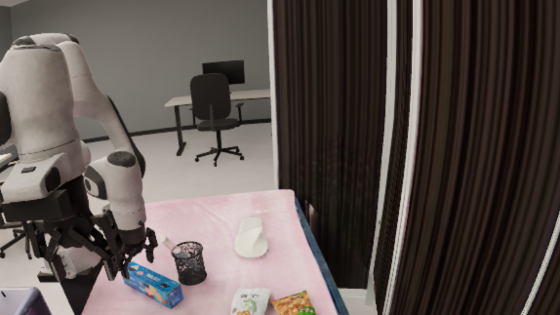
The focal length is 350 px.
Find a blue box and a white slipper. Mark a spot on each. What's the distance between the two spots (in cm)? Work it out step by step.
Blue box: at (153, 287), depth ≈ 84.4 cm
White slipper: at (246, 239), depth ≈ 111.1 cm
Difference across the image ≈ 23.7 cm
Depth difference = 111.1 - 84.4 = 26.7 cm
Distance = sqrt(difference across the image^2 + depth difference^2) = sqrt(23.7^2 + 26.7^2) = 35.7 cm
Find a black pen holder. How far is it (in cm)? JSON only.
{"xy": [190, 277], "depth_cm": 92.5}
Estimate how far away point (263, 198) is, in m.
1.457
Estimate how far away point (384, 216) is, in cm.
149.7
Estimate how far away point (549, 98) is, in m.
0.485
